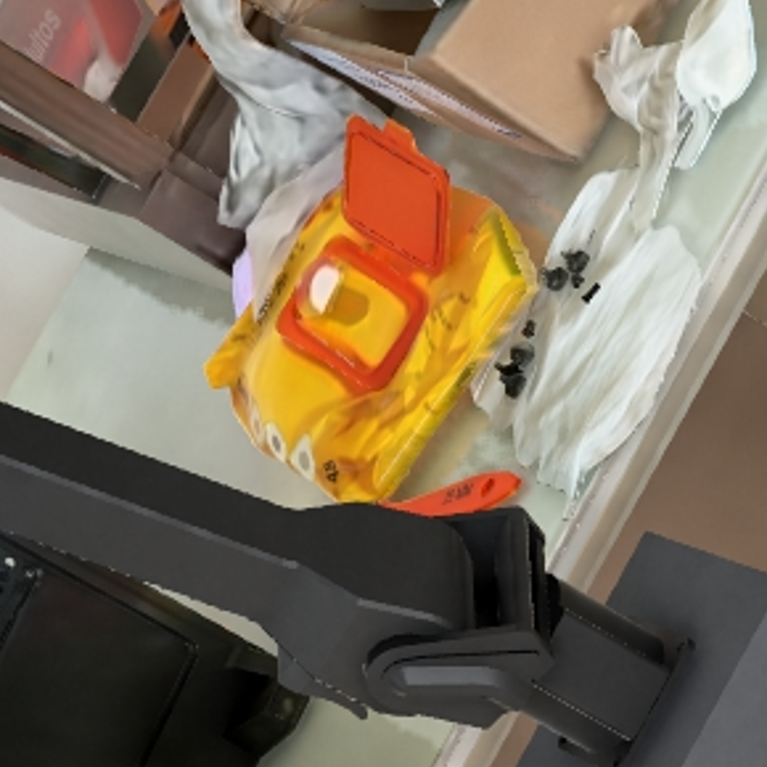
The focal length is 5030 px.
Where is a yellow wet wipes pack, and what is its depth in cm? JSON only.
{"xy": [323, 382], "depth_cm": 247.1}
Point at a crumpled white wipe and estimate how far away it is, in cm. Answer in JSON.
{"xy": [723, 35], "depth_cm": 232.7}
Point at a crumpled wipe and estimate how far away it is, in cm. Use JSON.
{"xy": [649, 99], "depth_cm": 236.7}
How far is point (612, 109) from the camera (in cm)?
243.9
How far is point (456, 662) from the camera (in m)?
2.058
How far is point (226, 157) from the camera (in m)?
2.635
